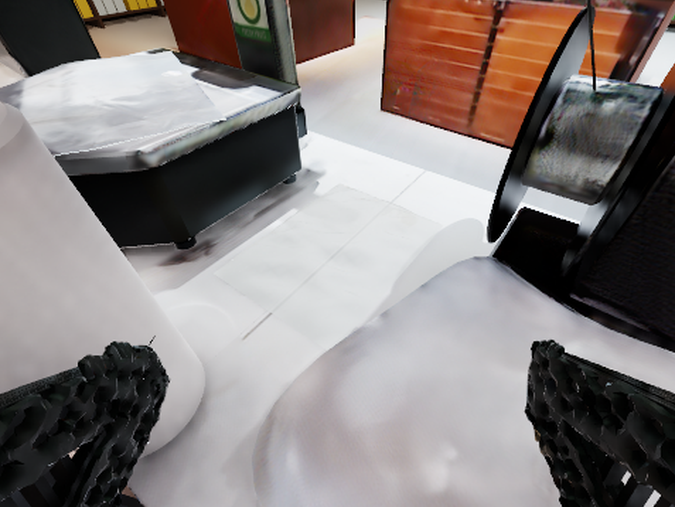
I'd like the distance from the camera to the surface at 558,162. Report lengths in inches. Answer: 11.0 inches
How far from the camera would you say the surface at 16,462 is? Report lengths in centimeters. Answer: 4.8 centimeters
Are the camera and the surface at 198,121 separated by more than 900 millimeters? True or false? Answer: false
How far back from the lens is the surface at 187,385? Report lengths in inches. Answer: 11.3 inches
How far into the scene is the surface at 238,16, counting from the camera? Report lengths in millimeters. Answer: 598 millimeters
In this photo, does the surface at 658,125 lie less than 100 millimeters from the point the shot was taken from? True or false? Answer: false
